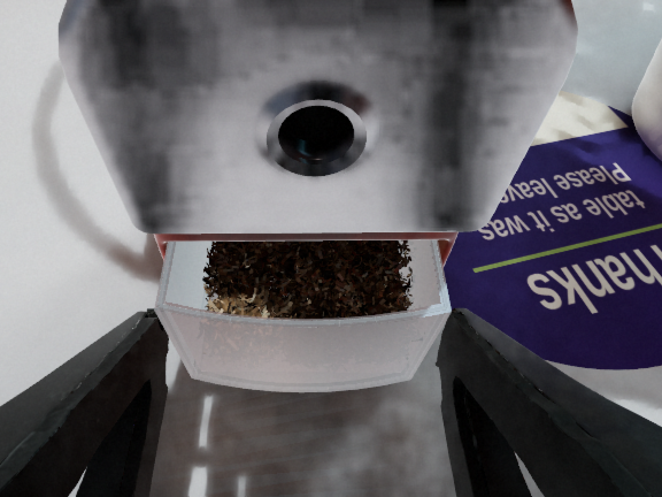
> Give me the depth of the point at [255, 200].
Estimated at 6.6 centimeters.
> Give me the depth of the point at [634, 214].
Estimated at 16.7 centimeters.
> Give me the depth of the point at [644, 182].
Estimated at 17.7 centimeters.
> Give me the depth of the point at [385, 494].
Estimated at 11.2 centimeters.
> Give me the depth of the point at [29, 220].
Estimated at 15.0 centimeters.
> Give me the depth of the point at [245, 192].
Estimated at 6.4 centimeters.
